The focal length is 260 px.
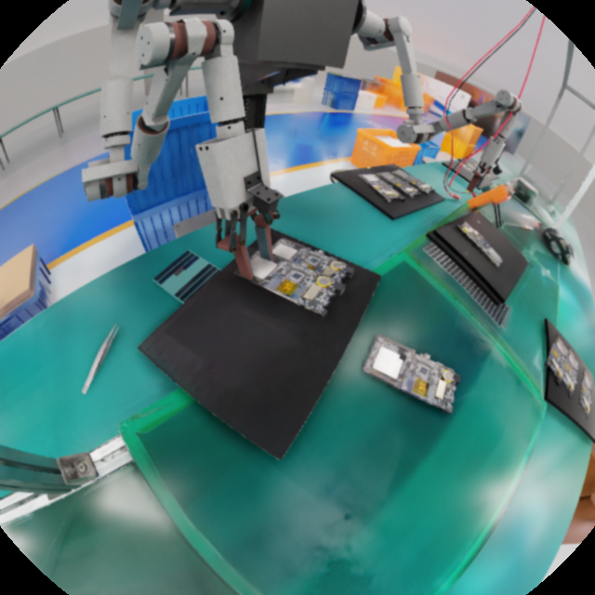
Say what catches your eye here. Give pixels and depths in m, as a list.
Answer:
- black tray (368, 194): 0.665 m
- circuit board (278, 274): 0.387 m

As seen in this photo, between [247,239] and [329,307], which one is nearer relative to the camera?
[329,307]

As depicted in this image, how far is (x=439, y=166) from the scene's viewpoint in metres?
1.017

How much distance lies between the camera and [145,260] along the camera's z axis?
43.8 centimetres

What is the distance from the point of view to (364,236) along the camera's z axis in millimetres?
561

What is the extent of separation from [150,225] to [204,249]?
0.893 metres

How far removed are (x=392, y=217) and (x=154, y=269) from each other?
565 mm

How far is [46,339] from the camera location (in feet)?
0.998

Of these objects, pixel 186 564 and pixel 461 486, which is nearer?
pixel 186 564

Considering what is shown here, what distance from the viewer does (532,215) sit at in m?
0.958

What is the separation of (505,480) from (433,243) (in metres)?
0.530

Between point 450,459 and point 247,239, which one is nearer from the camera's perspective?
point 450,459

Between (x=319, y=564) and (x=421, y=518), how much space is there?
0.474 ft

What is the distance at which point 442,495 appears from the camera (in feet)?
0.793

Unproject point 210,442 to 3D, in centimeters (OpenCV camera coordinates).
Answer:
(-10.4, 17.5, 26.5)

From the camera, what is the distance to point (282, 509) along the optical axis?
0.227 metres

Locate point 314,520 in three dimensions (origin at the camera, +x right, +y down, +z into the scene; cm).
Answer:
(2.0, 25.9, 22.3)

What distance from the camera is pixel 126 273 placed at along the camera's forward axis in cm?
41.4
